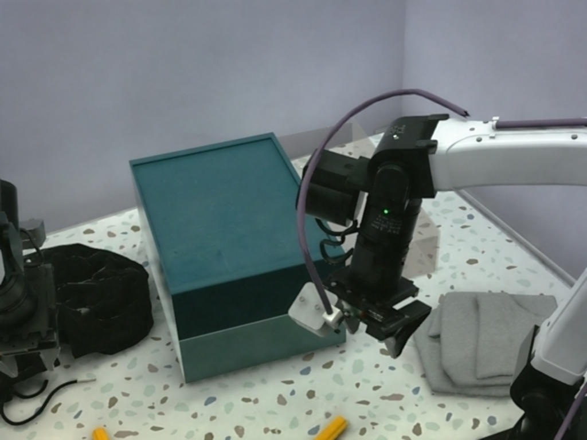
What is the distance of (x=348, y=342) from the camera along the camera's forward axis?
122.7 centimetres

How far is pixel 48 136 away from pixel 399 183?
754 millimetres

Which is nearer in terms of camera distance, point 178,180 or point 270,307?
point 270,307

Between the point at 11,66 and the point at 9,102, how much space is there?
5.9 centimetres

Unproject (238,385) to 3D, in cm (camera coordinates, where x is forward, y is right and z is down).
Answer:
(117.0, -7.3, 22.1)

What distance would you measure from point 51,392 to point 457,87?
837 mm

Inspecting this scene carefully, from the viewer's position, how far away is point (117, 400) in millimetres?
1158

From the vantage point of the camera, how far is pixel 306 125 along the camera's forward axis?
5.328ft

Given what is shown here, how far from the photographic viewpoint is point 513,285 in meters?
1.309

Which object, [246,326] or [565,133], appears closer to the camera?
[565,133]

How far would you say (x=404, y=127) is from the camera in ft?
2.846

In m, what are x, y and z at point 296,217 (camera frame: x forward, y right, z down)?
(1.198, 0.004, -0.003)

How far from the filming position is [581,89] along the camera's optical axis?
1.240 metres

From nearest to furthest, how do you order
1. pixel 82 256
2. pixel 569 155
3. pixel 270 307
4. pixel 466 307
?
pixel 569 155 < pixel 270 307 < pixel 466 307 < pixel 82 256

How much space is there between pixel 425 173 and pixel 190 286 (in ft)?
1.231

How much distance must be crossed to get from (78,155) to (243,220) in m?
0.391

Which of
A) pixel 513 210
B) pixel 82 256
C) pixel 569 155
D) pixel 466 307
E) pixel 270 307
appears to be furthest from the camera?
pixel 513 210

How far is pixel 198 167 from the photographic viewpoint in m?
1.310

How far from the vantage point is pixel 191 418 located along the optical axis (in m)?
1.127

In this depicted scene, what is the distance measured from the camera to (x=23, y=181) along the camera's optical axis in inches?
55.99

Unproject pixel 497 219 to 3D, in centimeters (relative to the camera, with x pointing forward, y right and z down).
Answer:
(146.3, 34.0, -0.1)

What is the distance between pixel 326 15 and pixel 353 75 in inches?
5.51

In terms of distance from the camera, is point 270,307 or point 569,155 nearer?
point 569,155
